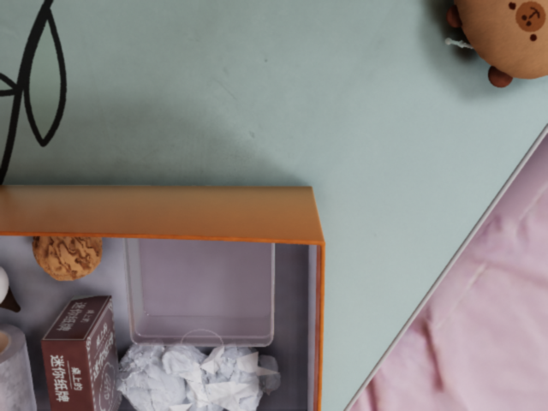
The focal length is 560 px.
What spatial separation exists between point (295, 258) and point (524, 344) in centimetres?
20.5

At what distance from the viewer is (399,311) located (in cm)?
27.9

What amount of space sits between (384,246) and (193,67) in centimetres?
12.1

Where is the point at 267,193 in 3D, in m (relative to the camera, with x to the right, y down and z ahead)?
(-0.003, -0.005, 0.245)

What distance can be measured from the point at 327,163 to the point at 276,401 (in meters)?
0.130

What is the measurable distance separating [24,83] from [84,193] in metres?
0.055

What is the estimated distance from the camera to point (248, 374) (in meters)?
0.259

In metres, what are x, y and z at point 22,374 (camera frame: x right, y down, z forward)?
(-0.117, 0.078, 0.258)

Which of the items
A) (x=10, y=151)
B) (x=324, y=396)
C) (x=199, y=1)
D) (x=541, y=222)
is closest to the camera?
(x=199, y=1)

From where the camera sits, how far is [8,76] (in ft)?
0.793

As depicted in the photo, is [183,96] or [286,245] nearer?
[183,96]

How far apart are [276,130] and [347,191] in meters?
0.043

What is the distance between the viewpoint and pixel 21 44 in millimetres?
238

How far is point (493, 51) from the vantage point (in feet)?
0.704

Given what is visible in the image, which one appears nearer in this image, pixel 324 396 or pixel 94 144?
pixel 94 144

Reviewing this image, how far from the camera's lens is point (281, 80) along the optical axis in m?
0.243

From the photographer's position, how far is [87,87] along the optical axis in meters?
0.243

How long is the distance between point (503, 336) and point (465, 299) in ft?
0.130

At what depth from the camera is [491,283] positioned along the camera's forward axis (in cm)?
36.3

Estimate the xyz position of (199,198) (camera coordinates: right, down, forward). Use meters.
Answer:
(-0.032, -0.003, 0.236)

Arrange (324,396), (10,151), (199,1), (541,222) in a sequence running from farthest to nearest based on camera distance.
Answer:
(541,222) > (324,396) > (10,151) > (199,1)

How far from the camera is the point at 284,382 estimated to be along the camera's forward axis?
0.949ft

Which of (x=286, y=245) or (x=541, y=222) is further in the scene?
(x=541, y=222)
